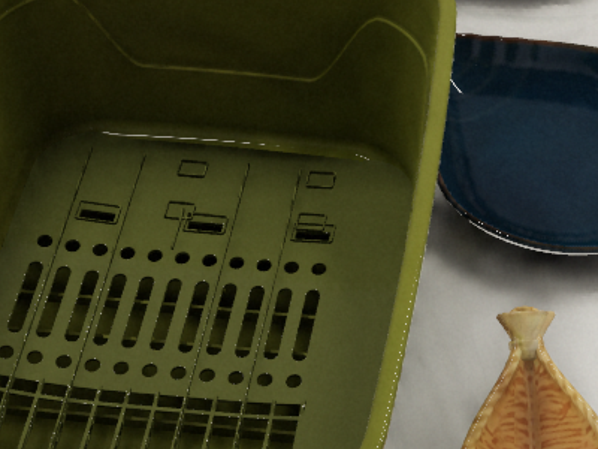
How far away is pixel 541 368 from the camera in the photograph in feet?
2.85

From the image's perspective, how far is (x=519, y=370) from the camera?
0.87 m

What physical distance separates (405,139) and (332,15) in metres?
0.09

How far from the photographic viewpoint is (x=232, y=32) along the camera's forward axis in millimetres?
971

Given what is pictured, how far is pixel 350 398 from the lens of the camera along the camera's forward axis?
887 millimetres

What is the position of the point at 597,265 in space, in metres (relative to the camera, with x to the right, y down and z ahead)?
(0.172, 0.024, 0.967)

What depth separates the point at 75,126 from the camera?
103.3cm

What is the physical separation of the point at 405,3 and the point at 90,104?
21.8 centimetres

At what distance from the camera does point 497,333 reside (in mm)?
940

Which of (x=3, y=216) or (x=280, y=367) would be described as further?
(x=3, y=216)

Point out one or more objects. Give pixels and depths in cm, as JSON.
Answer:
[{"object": "green plastic bin", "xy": [139, 136], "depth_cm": 103.0}, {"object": "dark blue drop-shaped dish", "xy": [574, 156], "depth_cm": 101.4}]

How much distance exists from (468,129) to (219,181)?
0.516 ft

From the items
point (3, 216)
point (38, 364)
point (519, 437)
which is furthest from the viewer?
point (3, 216)

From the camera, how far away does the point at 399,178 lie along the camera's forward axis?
98.8cm

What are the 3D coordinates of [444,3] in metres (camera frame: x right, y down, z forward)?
(0.075, -0.114, 0.870)

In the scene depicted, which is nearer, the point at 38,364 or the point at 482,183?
the point at 38,364

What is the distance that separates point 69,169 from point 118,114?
0.154 ft

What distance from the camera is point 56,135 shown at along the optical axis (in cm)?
103.0
